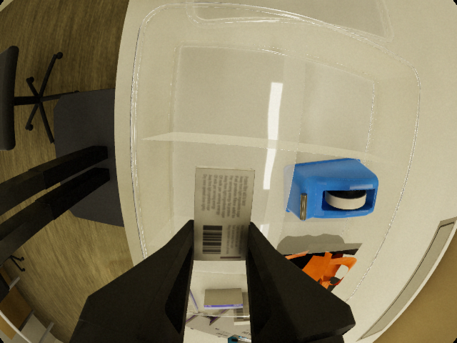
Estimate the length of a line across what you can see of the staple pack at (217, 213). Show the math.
Actual span: about 3.0 cm
Endpoints: (194, 212), (251, 215)
Apparent span = sqrt((251 - 194)^2 + (215 - 212)^2) = 57 px
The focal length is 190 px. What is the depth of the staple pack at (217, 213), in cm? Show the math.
Distance = focal length * actual span / apparent span = 190 * 3.0 / 57 = 10.0 cm
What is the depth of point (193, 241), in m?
0.102
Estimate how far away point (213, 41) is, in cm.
15.2
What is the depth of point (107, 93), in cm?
61.4
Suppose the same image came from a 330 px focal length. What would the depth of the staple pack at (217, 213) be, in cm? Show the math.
Distance = focal length * actual span / apparent span = 330 * 3.0 / 57 = 17.4 cm
